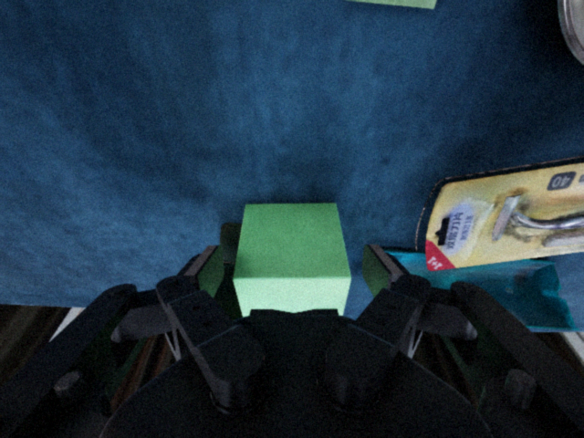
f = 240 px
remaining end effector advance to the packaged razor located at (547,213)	3.1 centimetres
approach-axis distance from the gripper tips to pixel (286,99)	0.7 centimetres
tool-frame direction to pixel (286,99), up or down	up
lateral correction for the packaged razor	right
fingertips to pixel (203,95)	10.5 centimetres
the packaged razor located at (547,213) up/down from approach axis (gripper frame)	up: 1.8 centimetres
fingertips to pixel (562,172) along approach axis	1.9 centimetres
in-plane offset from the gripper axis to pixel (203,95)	left: 4.9 centimetres / up: 9.2 centimetres
